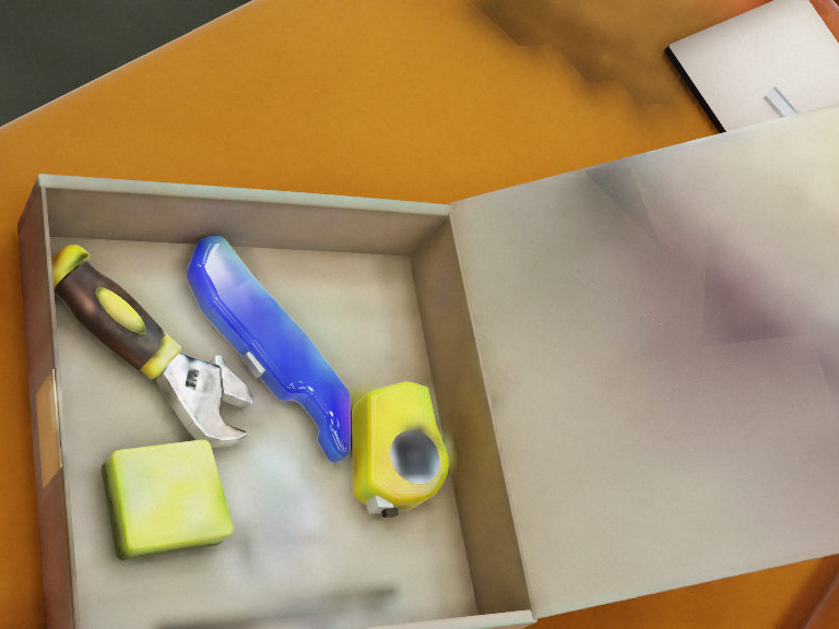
### How long does the blue utility knife measure from end to end? In cm, please.
13.2 cm

### What's the actual width across the yellow tape measure seen at (400, 427)? In cm, please.
5.1 cm

### Give your best guess for how wide the blue utility knife is. In cm, please.
3.7 cm

